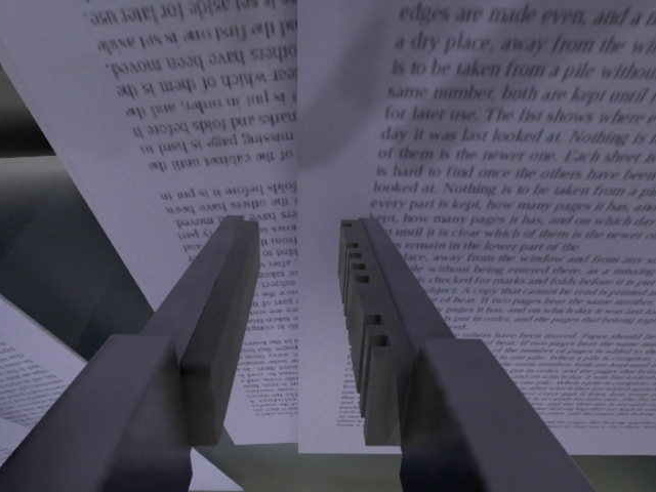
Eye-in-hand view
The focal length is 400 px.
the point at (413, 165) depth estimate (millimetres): 96
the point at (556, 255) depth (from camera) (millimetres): 119
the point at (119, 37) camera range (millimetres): 80
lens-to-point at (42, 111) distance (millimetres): 92
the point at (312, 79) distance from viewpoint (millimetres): 81
